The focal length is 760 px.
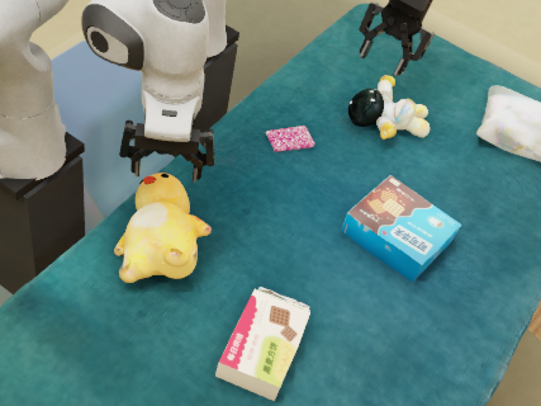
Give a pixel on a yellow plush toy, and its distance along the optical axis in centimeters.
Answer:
[169,223], 121.4 centimeters

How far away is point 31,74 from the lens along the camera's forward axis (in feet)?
3.917

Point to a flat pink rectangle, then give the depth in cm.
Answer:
(283, 140), 154.1 cm

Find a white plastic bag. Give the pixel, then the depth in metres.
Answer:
(516, 118), 1.650 metres

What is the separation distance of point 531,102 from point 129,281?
1007 millimetres

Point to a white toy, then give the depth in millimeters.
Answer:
[362, 103], 1571 millimeters

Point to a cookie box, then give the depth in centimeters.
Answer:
(404, 236), 136.0 centimeters

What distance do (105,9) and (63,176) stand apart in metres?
0.492

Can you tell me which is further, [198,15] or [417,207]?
[417,207]

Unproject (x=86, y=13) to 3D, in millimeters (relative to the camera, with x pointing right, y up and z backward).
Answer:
(-247, 255, -1013)

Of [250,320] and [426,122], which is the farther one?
[426,122]

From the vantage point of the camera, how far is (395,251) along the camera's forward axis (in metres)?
1.347

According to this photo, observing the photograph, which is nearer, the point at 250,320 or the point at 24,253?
the point at 250,320

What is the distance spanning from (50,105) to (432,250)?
28.09 inches

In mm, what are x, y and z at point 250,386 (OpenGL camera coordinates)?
(-31, -281, -1159)

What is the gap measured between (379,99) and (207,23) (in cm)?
66.3

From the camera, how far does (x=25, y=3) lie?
1.106m

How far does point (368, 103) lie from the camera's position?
1.569 m

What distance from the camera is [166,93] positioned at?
1.040 m

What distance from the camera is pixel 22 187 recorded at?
1.334m

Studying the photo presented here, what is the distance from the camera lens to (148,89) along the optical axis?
1.051m

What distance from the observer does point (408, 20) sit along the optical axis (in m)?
1.439
